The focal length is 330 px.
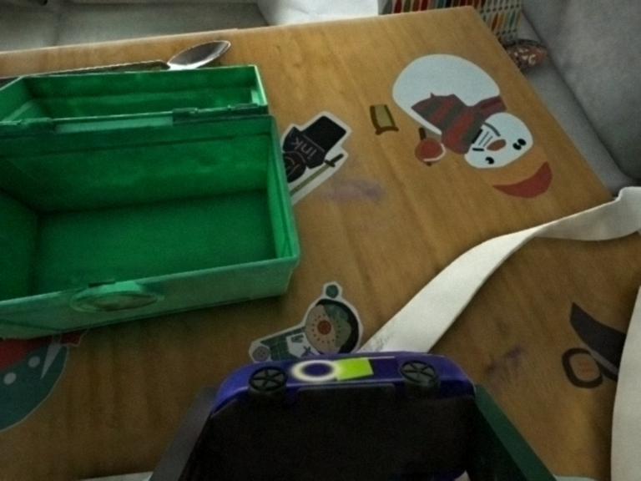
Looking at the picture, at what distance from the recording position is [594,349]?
18.6 cm

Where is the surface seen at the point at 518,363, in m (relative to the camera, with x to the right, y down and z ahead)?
(0.107, 0.067, 0.178)

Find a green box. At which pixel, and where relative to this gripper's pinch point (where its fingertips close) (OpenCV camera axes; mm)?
(179, 166), offset (-79, -86, 70)

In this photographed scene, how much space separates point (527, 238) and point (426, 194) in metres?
0.064

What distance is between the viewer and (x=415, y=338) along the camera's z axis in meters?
0.170

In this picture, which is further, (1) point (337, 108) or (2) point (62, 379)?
(1) point (337, 108)

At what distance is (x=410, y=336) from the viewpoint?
0.562 feet

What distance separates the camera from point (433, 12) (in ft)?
0.985

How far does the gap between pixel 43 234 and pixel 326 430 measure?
187mm

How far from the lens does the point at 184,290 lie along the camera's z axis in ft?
0.464

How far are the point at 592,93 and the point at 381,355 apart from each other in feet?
4.219

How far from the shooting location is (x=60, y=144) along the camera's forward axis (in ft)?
0.477

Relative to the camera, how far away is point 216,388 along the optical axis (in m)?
0.088

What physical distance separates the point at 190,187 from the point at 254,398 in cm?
14.1

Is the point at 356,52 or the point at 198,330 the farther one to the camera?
the point at 356,52

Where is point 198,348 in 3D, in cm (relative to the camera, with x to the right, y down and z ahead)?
(-6.1, 5.4, 16.6)

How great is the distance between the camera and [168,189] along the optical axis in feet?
0.606

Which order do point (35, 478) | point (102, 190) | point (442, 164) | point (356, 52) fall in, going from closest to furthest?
1. point (35, 478)
2. point (102, 190)
3. point (442, 164)
4. point (356, 52)

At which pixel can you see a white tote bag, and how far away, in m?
(622,221), 0.211 m
